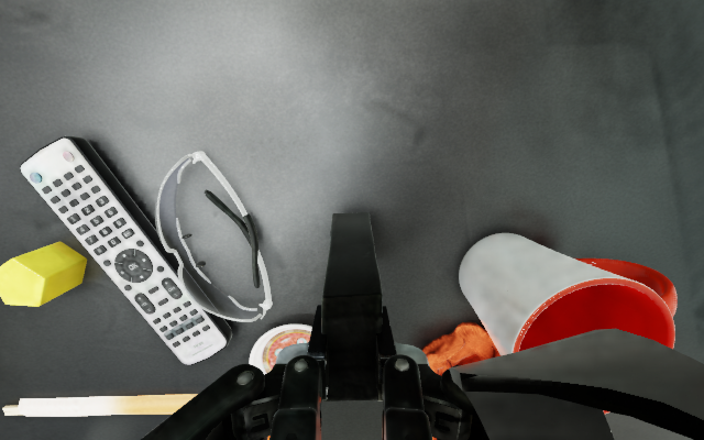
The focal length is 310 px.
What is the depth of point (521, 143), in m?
0.25
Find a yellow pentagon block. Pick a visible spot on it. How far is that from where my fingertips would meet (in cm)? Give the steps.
Where the fingertips would meet: at (351, 322), depth ≈ 15.4 cm
Yellow pentagon block: at (47, 277), depth ≈ 23.2 cm
Ahead = object depth - fingertip depth = 23.2 - 15.4 = 7.8 cm
Right of the fingertips ≈ -22.9 cm
Down from the fingertips ≈ -0.7 cm
Straight-line distance = √(ahead² + right² + down²) = √(7.8² + (-22.9)² + (-0.7)²) = 24.2 cm
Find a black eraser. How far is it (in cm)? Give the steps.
Position in the image: (351, 315)
Opposite edges: (321, 306), (382, 306)
Size in pixels = 382 - 321 = 61 px
True size ≈ 2.5 cm
Depth = focal length × true size / size in pixels = 310 × 2.5 / 61 = 12.7 cm
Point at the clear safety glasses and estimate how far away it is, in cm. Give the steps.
Position in the image: (228, 304)
Opposite edges: (175, 164), (249, 322)
Size in pixels = √((249 - 175)² + (322 - 164)²) = 174 px
True size ≈ 14.1 cm
Depth = focal length × true size / size in pixels = 310 × 14.1 / 174 = 25.1 cm
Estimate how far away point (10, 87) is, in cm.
23.3
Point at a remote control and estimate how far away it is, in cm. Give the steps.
Position in the image: (129, 237)
Opposite edges: (45, 146), (218, 351)
Size in pixels = √((218 - 45)² + (351 - 146)²) = 268 px
True size ≈ 20.4 cm
Depth = focal length × true size / size in pixels = 310 × 20.4 / 268 = 23.6 cm
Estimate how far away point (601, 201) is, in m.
0.26
